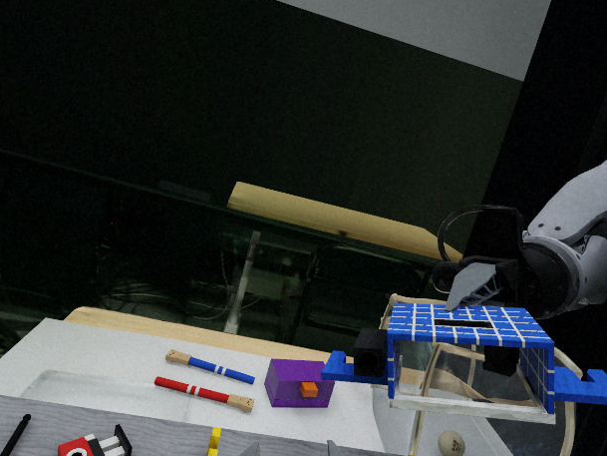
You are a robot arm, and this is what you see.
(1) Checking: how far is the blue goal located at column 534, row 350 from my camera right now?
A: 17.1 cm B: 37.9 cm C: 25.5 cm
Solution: C
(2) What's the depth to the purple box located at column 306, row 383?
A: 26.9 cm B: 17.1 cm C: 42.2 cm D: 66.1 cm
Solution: D
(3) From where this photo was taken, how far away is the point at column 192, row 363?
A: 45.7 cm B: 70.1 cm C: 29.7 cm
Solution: B
